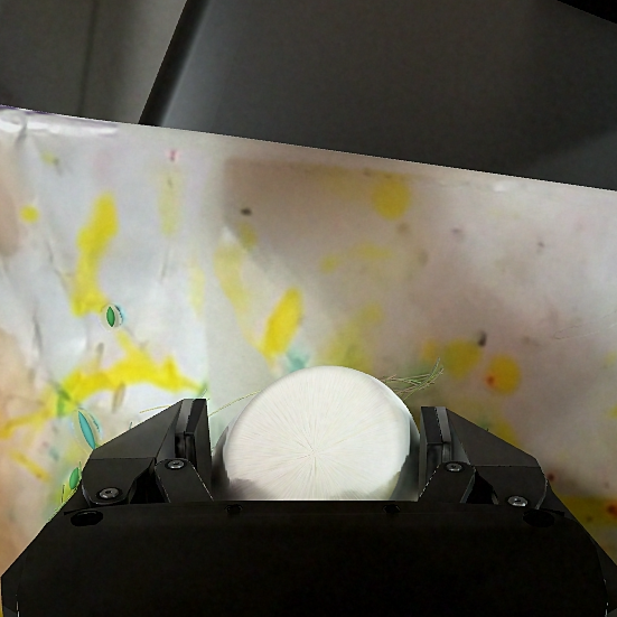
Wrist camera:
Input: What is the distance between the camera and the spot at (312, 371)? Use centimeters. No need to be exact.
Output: 19
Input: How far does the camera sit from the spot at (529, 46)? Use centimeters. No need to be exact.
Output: 54
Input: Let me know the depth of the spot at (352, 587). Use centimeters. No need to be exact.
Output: 10
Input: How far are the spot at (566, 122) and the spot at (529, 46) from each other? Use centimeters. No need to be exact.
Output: 5
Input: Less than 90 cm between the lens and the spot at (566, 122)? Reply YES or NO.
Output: YES
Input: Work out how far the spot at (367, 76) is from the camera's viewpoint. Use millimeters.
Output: 542
